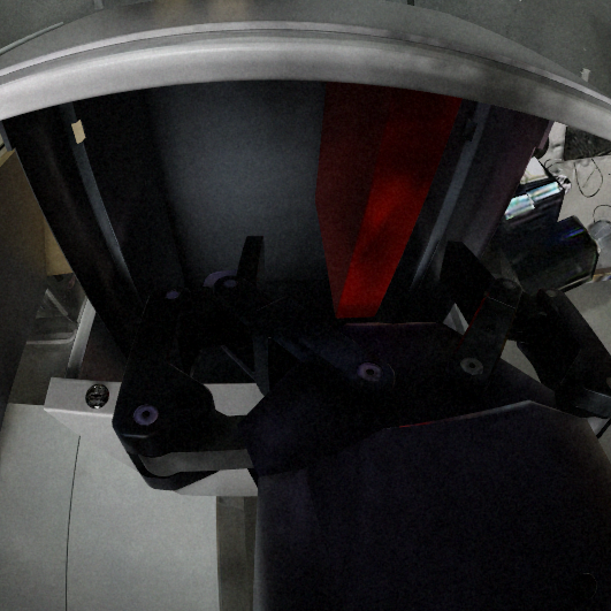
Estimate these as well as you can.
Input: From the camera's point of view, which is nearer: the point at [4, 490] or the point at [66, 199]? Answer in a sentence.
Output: That's the point at [66, 199].
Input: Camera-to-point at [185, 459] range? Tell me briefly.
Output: Roughly 3 inches from the viewpoint.
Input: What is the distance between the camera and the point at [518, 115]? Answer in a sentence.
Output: It's about 7 inches away.
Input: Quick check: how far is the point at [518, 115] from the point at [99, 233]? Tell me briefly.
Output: Roughly 14 inches in a straight line.
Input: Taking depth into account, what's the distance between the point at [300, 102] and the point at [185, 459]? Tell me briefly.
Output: Best guess: 15 inches.
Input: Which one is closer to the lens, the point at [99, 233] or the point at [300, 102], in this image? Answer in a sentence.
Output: The point at [99, 233] sits closer.
